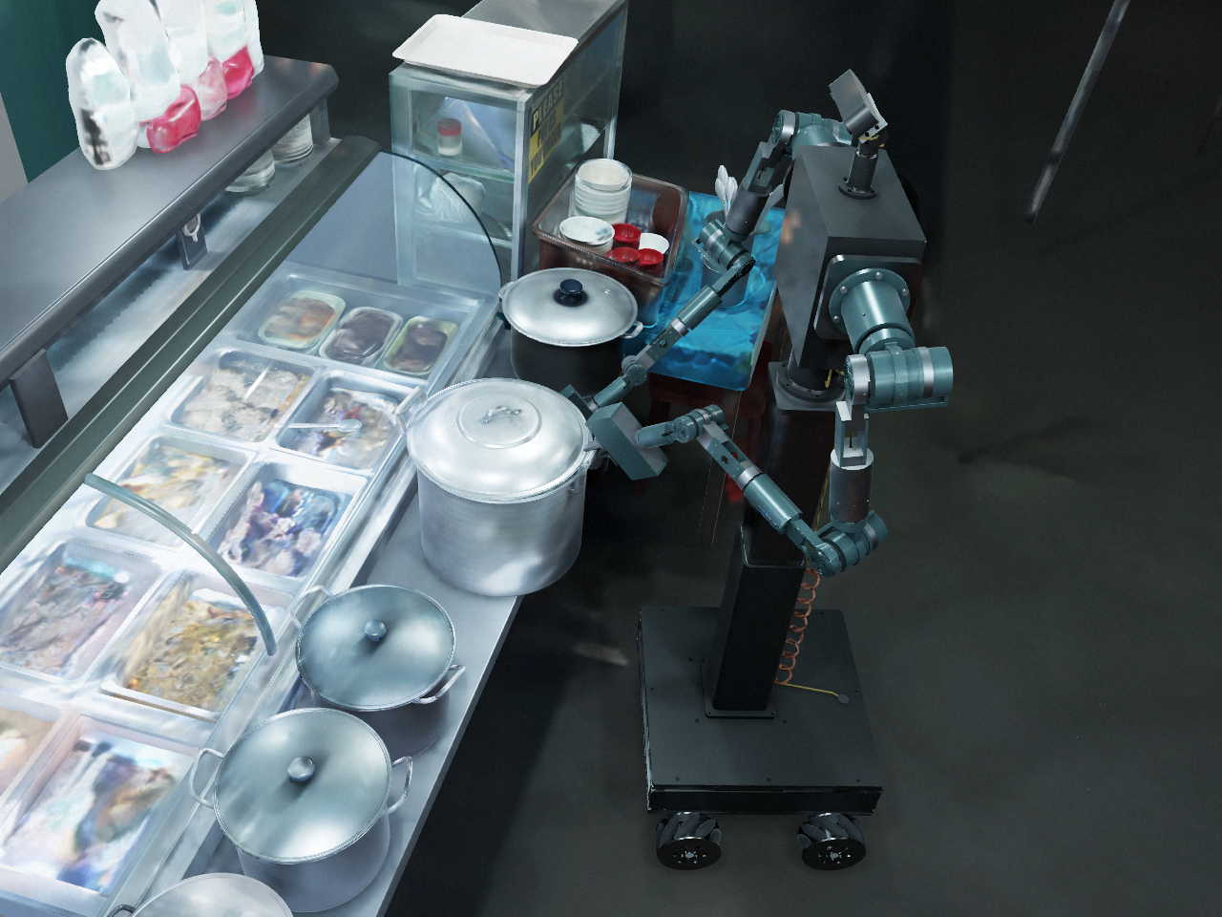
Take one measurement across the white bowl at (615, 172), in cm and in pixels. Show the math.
True size ~ 15.2 cm
Edges: (576, 174), (631, 174)
Apparent size = 631 - 576 = 55 px
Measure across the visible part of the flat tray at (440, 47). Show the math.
True size ~ 39.2 cm
Edges: (410, 37), (561, 64)
Apparent size = sqrt((561 - 410)**2 + (64 - 37)**2) = 153 px
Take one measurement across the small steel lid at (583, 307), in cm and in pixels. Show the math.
True size ~ 34.1 cm
Edges: (502, 307), (637, 307)
Apparent size = 637 - 502 = 135 px
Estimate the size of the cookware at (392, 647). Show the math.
True size ~ 28.2 cm
Edges: (295, 647), (456, 647)
Apparent size = 456 - 295 = 161 px
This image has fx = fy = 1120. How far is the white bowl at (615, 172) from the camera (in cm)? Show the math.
Depth = focal length * true size / apparent size = 1120 * 15.2 / 55 = 309.5 cm
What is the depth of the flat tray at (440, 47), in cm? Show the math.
Depth = focal length * true size / apparent size = 1120 * 39.2 / 153 = 287.0 cm
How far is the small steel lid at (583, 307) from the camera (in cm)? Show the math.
Depth = focal length * true size / apparent size = 1120 * 34.1 / 135 = 282.9 cm
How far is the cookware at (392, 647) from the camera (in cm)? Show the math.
Depth = focal length * true size / apparent size = 1120 * 28.2 / 161 = 196.2 cm
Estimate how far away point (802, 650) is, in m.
2.964
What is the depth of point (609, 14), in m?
3.095
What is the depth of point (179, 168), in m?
2.241
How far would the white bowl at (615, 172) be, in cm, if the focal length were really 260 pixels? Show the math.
Depth = focal length * true size / apparent size = 260 * 15.2 / 55 = 71.9 cm
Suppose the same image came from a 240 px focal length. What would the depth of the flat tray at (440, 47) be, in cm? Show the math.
Depth = focal length * true size / apparent size = 240 * 39.2 / 153 = 61.5 cm
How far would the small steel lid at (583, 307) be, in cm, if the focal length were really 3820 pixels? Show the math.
Depth = focal length * true size / apparent size = 3820 * 34.1 / 135 = 964.9 cm
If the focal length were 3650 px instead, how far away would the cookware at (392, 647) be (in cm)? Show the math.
Depth = focal length * true size / apparent size = 3650 * 28.2 / 161 = 639.3 cm
